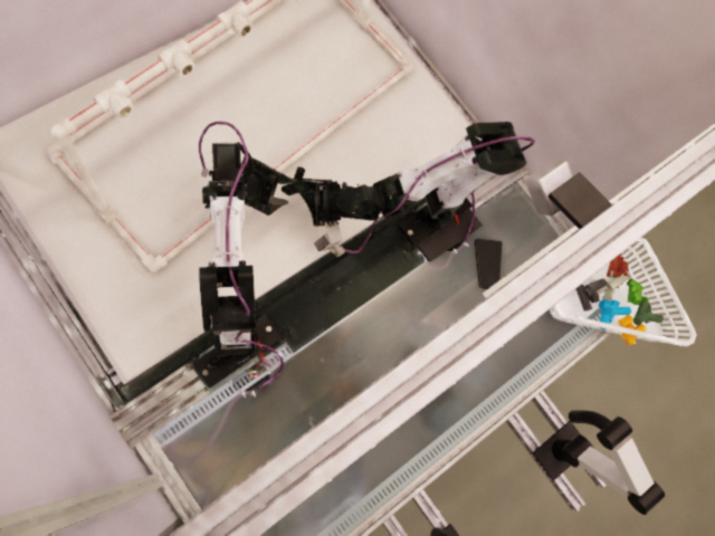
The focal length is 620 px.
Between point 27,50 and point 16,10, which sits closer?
point 16,10

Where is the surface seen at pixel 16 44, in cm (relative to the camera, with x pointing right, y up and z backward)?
(-75.0, 49.3, -137.1)

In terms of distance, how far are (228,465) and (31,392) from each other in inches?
21.39

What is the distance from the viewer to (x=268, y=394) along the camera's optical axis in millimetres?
1456

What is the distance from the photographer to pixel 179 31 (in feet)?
5.52

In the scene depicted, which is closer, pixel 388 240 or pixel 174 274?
pixel 174 274

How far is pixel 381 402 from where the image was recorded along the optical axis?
514mm

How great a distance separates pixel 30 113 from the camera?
1578 millimetres

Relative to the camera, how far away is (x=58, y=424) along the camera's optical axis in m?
0.99

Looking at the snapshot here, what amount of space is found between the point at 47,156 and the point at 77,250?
258 mm

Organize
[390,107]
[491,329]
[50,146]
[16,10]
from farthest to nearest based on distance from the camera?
1. [390,107]
2. [50,146]
3. [16,10]
4. [491,329]

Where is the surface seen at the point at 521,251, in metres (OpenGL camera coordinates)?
(0.432, 0.043, -1.646)

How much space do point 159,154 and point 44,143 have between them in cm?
27.7

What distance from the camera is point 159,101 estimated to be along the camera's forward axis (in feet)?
5.32

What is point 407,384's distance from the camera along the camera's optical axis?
52.1cm

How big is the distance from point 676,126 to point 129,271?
4.056 feet

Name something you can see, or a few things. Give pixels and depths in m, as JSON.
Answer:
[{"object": "thin dark slab", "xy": [493, 250], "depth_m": 1.626}]

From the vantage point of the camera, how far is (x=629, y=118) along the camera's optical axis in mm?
1313
